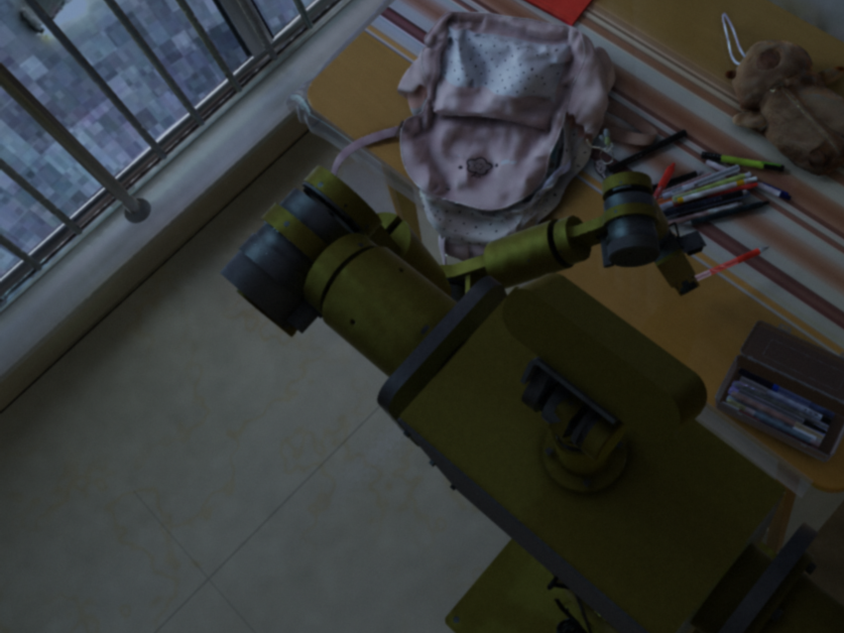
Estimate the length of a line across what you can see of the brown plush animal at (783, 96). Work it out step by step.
Physical span: about 15.6 cm
Opposite edges: (765, 136), (806, 50)
Span in pixels = sqrt((806 - 765)^2 + (136 - 50)^2) = 95 px
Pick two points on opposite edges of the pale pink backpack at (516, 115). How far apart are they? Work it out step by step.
Physical span: about 41.9 cm
Opposite edges: (429, 222), (584, 34)
Span in pixels = sqrt((584 - 429)^2 + (222 - 34)^2) = 244 px
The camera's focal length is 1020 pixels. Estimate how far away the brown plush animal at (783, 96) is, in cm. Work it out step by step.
Distance from the camera = focal length * physical span / span in pixels = 1020 * 15.6 / 95 = 167.5 cm
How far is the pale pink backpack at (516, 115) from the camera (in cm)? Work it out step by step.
Distance from the camera = focal length * physical span / span in pixels = 1020 * 41.9 / 244 = 175.2 cm
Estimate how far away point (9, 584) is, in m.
2.388
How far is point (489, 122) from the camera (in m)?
1.767
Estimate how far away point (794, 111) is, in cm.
167.6
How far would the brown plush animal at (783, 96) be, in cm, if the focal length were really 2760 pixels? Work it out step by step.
Distance from the camera = focal length * physical span / span in pixels = 2760 * 15.6 / 95 = 453.2 cm
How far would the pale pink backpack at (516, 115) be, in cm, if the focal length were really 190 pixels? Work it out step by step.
Distance from the camera = focal length * physical span / span in pixels = 190 * 41.9 / 244 = 32.6 cm
